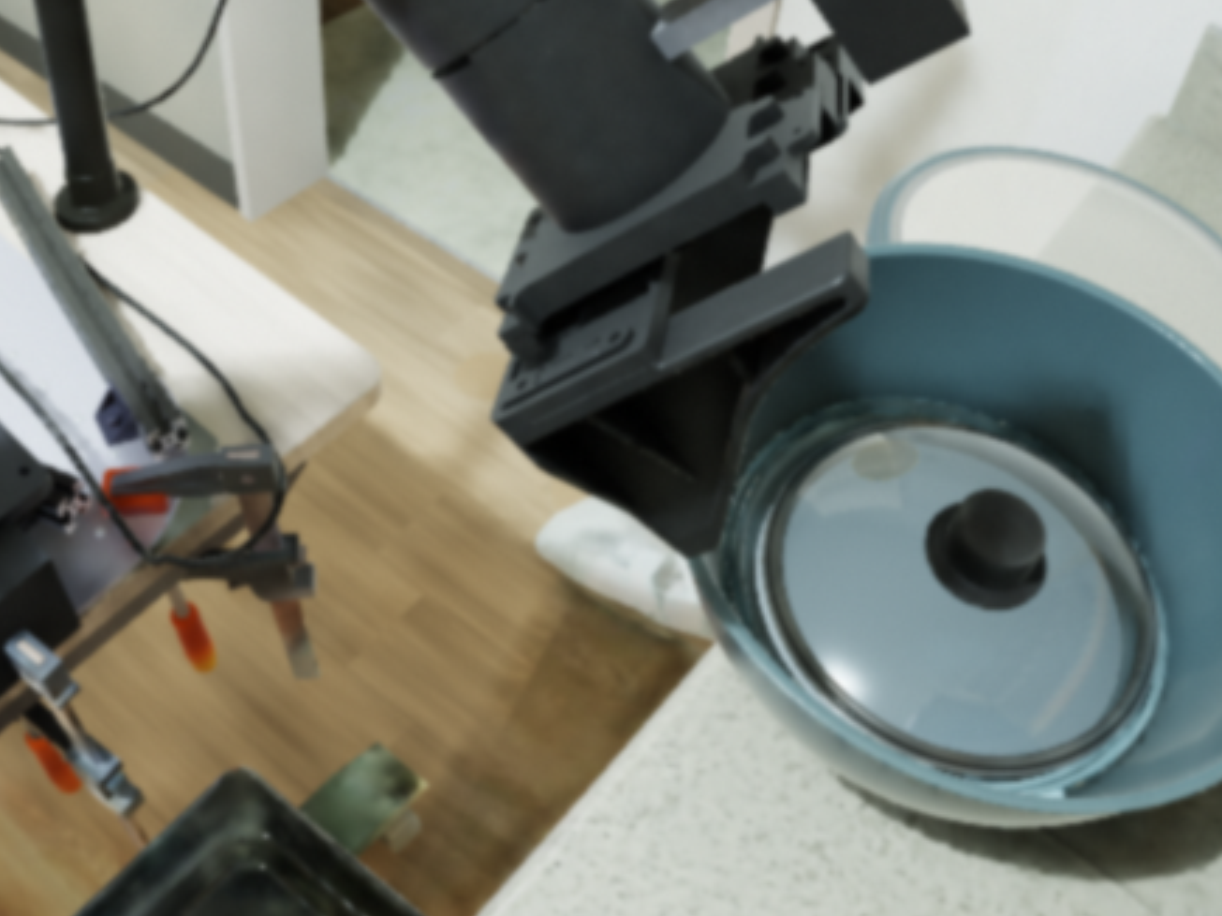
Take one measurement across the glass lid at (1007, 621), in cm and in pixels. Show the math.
True span ≈ 19.2 cm
Endpoints: (773, 504), (1146, 691)
Span in the image = √((1146 − 773)² + (691 − 504)²) = 417 px
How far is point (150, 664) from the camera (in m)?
1.424
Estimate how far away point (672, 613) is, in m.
1.450
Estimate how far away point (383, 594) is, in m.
1.545
